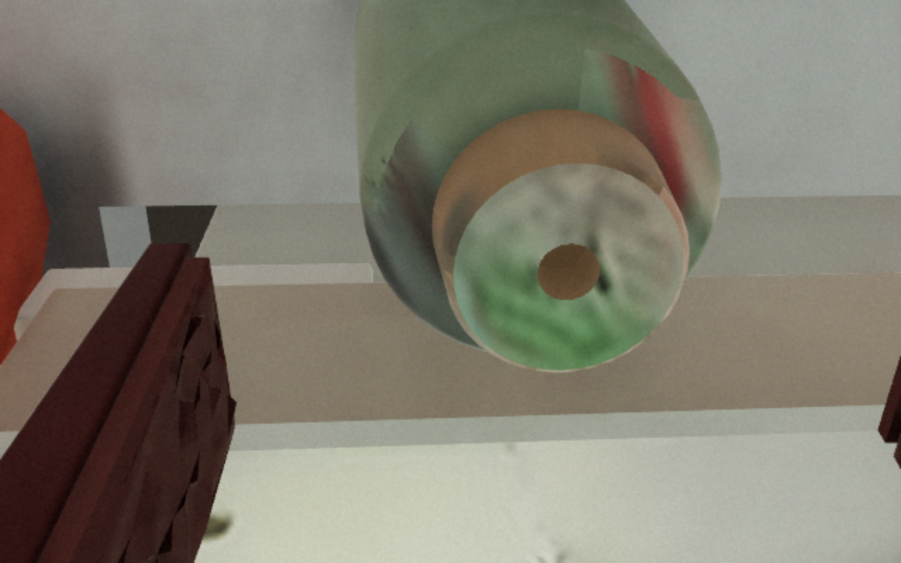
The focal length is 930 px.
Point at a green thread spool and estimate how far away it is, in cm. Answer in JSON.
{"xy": [583, 140], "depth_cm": 10.4}
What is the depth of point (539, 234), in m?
0.10
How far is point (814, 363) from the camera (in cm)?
16.9
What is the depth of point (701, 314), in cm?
18.5
